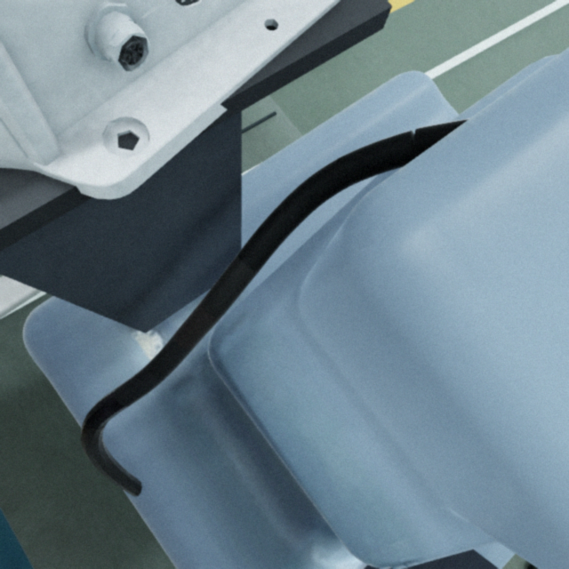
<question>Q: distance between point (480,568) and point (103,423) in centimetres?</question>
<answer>roughly 33.5 cm</answer>
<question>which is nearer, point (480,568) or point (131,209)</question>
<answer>It looks like point (131,209) is nearer.</answer>
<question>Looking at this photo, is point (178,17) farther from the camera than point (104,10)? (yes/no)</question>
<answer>yes</answer>
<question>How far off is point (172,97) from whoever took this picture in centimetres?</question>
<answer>I'd say 15.2 cm.</answer>
